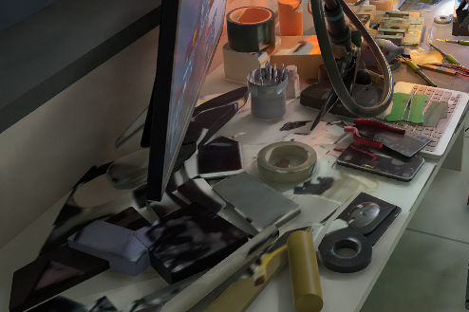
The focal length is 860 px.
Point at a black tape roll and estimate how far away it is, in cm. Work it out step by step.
Position in the image: (331, 263)
Edge pixels: (318, 252), (371, 252)
Size in pixels = 371 - 318 = 53 px
Actual size ≈ 7.7 cm
Depth = focal length · actual size / size in pixels = 860 · 7.7 / 53 = 124.9 cm
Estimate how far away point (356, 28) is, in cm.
184.2
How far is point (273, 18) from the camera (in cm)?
172.8
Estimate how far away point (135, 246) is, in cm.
125.1
